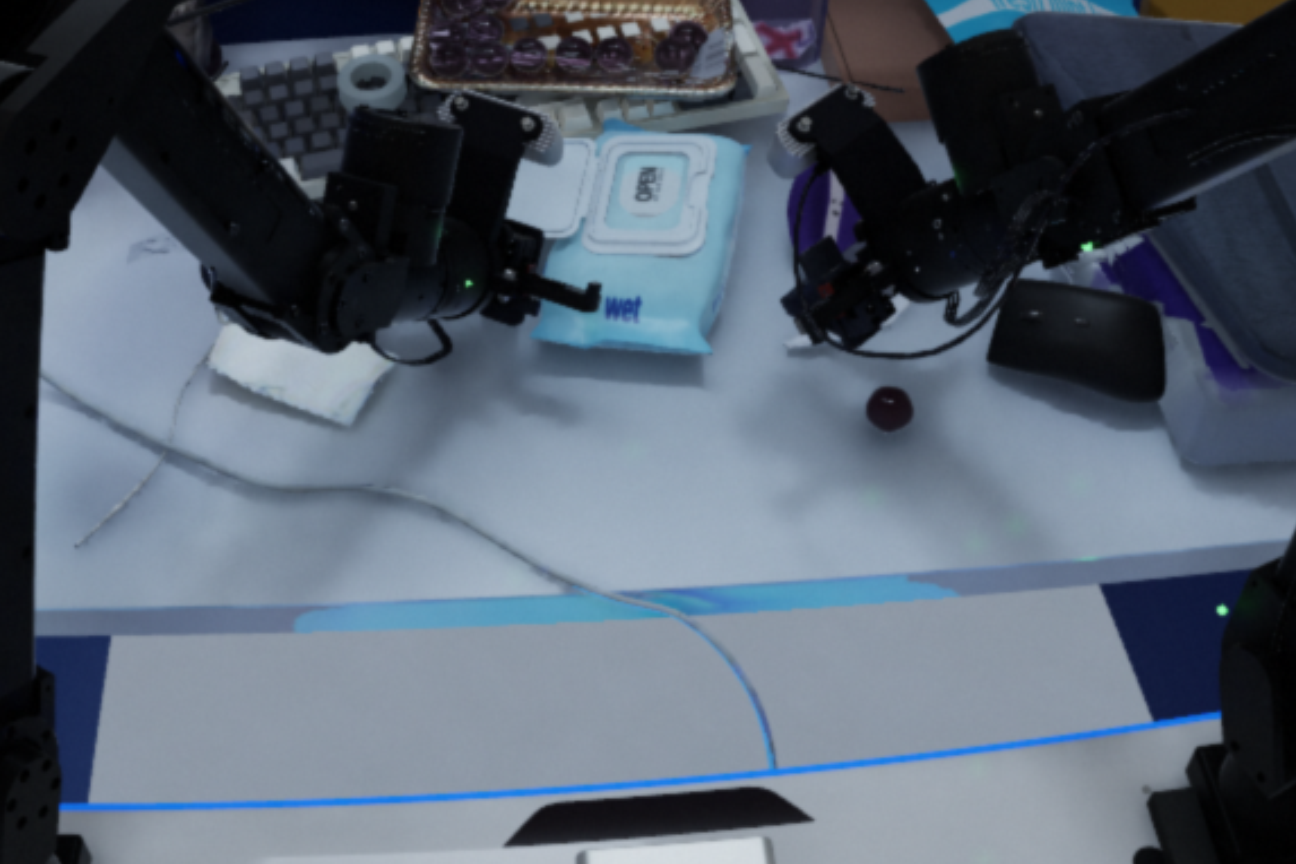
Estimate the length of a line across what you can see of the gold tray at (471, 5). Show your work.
Physical size ≈ 23.6 cm
Edge pixels: (416, 30), (734, 41)
Size in the image = sqrt((734 - 416)^2 + (41 - 30)^2) = 318 px
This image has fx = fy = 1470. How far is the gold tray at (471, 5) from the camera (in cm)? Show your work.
Depth = focal length * physical size / size in the image = 1470 * 23.6 / 318 = 109.1 cm
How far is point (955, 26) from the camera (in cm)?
111.0
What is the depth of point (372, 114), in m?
0.746
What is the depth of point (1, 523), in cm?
53.5
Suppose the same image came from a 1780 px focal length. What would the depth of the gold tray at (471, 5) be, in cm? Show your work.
Depth = focal length * physical size / size in the image = 1780 * 23.6 / 318 = 132.1 cm
